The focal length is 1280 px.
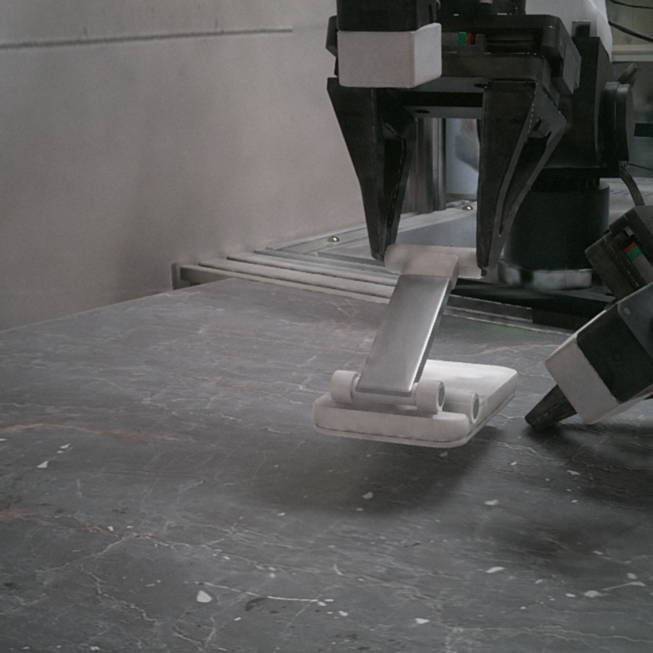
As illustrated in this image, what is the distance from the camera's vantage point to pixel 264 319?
2.705 feet

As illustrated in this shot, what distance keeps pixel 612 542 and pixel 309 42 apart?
692mm

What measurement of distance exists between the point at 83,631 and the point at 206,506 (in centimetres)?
10.9

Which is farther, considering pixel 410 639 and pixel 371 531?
pixel 371 531

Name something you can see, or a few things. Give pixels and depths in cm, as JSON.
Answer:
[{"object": "white plastic holder", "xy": [428, 417], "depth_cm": 50.4}]

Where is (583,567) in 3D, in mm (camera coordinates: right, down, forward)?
(91, 85, 452)

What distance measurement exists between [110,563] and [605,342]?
19.9 centimetres

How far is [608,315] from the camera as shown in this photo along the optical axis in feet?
1.516

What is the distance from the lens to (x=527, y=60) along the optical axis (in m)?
0.522

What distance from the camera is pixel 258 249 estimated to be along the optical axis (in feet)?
3.480

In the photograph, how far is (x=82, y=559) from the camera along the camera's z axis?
0.476 m

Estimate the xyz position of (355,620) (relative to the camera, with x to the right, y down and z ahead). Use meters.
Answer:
(0.010, 0.097, 0.421)

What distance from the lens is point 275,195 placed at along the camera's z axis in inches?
42.14

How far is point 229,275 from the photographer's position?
0.966 metres

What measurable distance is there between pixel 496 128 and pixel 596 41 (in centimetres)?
23.3

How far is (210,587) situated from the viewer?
0.449 metres

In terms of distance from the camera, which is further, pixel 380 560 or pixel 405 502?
pixel 405 502

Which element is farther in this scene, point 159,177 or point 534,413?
point 159,177
